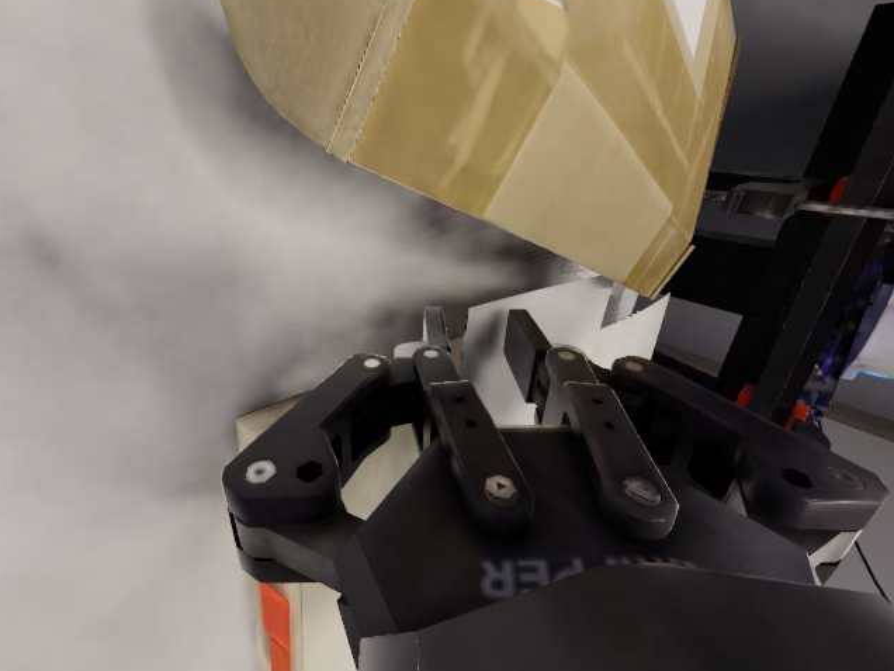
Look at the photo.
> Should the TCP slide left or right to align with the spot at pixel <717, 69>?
Right.
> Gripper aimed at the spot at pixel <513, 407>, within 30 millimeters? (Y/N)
N.
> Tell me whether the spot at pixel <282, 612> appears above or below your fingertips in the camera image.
Below.
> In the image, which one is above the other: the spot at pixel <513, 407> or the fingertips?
The fingertips.
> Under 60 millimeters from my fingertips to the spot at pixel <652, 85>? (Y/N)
N.
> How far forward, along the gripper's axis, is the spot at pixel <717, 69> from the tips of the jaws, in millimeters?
97 millimeters.
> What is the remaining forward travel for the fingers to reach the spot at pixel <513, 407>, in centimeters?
2 centimeters.
